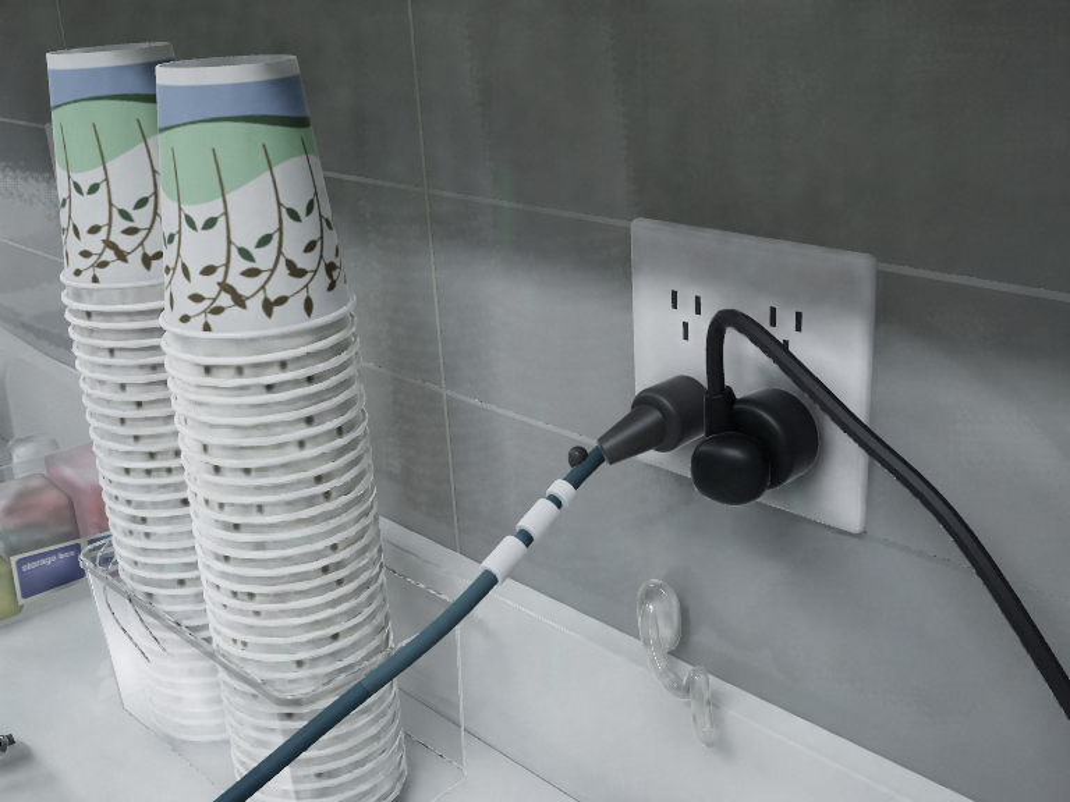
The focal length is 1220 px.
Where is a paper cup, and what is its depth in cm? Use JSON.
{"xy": [279, 227], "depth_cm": 52.6}
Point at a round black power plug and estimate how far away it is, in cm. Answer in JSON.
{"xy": [755, 442], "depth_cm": 46.2}
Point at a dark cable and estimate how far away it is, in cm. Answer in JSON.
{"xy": [420, 643], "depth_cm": 45.1}
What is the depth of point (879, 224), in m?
0.43
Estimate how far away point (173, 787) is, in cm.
67.4
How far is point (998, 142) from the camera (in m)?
0.39
